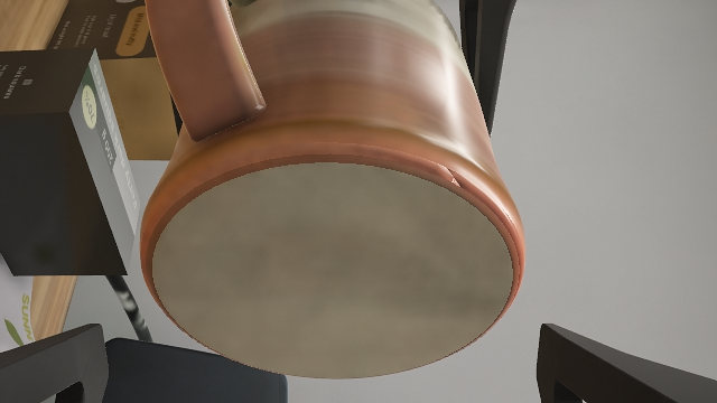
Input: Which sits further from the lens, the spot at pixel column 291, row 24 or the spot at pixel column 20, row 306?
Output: spot at pixel column 20, row 306
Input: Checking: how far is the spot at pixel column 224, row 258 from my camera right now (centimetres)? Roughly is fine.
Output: 16
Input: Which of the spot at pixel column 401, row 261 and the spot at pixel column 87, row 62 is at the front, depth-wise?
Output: spot at pixel column 401, row 261
